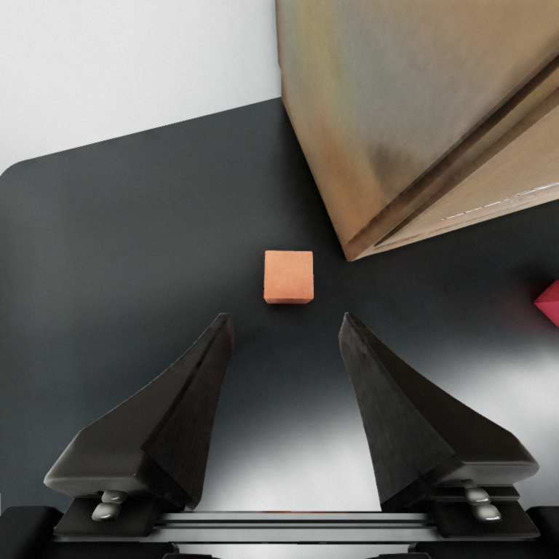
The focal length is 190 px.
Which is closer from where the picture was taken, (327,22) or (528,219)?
(327,22)

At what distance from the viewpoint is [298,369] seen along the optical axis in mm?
151

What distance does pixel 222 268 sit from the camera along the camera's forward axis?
0.554ft

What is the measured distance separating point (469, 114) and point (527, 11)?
0.02 m

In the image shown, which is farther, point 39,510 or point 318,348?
point 318,348

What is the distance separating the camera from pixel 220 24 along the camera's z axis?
0.501ft

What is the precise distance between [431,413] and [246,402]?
0.422ft

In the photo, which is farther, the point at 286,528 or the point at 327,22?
the point at 327,22

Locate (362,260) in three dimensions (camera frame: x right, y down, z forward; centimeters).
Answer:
(7.6, -1.8, 17.1)

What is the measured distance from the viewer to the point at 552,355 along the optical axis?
154 millimetres

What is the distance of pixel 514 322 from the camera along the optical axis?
0.16 m

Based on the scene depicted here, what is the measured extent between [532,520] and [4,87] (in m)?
0.37

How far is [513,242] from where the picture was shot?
0.576ft

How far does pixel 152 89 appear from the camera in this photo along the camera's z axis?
6.94 inches

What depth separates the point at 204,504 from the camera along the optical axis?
0.13 m

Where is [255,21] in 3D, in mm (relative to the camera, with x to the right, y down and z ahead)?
(-21, -217, 157)

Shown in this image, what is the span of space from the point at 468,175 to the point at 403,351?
13.7cm
